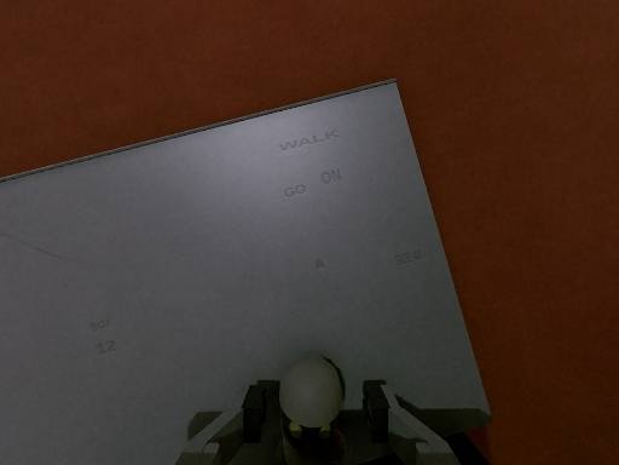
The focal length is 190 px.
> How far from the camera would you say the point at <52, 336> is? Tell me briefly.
Around 0.124 m.
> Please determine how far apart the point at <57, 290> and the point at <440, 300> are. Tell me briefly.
Estimated: 0.255 m.
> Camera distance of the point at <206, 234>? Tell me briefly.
About 0.127 m from the camera.
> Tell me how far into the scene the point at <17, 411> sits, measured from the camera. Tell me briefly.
Looks like 0.124 m.
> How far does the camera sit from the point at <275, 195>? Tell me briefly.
Maybe 0.128 m.
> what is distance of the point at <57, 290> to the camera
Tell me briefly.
About 0.124 m from the camera.
